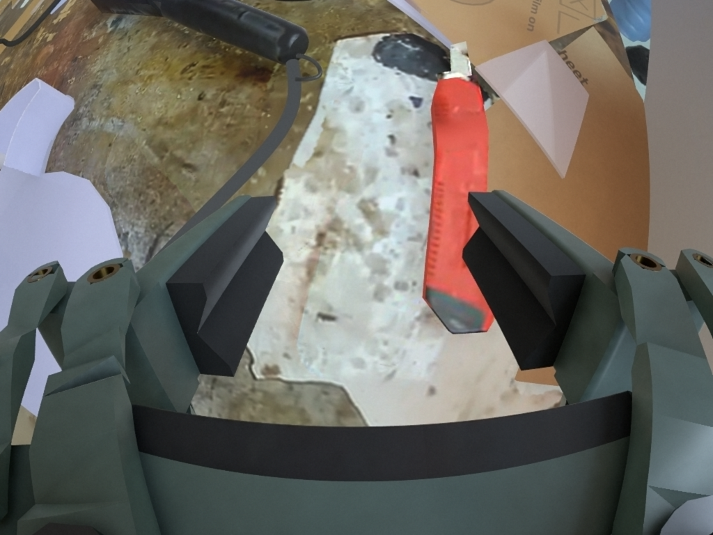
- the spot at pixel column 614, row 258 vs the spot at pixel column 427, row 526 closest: the spot at pixel column 427, row 526
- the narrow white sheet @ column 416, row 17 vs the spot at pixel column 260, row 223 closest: the spot at pixel column 260, row 223
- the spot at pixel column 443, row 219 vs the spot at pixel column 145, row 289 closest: the spot at pixel column 145, row 289
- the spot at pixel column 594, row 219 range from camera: 17.0 centimetres
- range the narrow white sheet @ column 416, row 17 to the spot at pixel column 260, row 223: 20.3 centimetres
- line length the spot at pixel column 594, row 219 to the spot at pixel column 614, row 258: 2.9 centimetres
